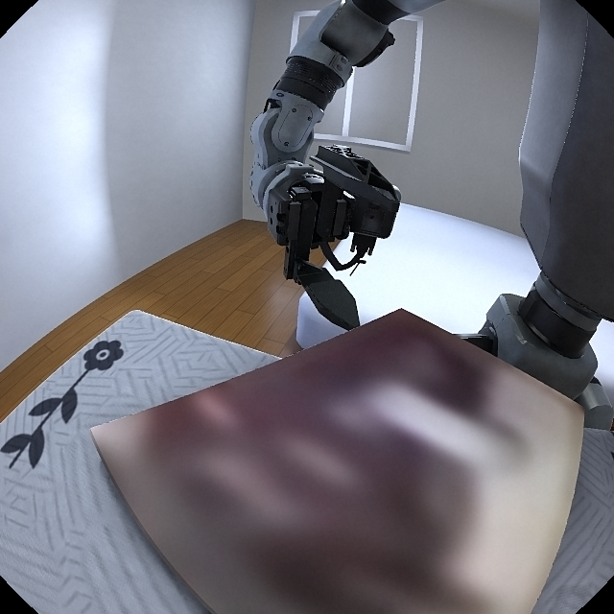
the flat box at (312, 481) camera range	6 centimeters
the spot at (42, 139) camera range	77 centimeters
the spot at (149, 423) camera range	7 centimeters
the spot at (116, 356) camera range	12 centimeters
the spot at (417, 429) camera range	8 centimeters
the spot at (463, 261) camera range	105 centimeters
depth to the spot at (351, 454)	7 centimeters
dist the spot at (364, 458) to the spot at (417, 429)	2 centimeters
